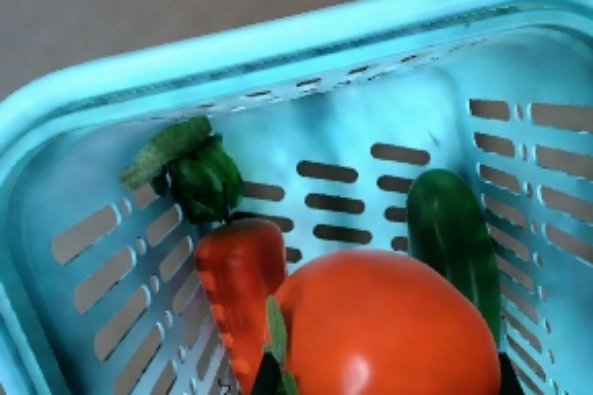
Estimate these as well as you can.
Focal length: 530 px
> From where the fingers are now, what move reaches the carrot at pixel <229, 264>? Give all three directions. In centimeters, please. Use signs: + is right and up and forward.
(-7.0, 0.9, 7.7)
